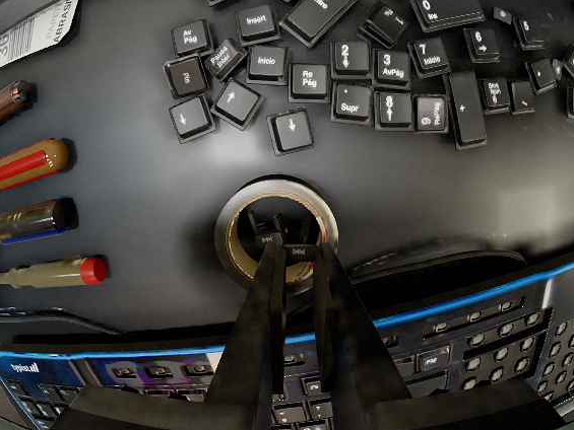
[INFO] camera-to-pausa keycap at (x=220, y=70) distance: 0.13 meters
[INFO] viewer distance to the blue brown handled screwdriver at (x=56, y=215): 0.14 meters
[INFO] the surface at (x=122, y=228) depth value: 0.16 meters
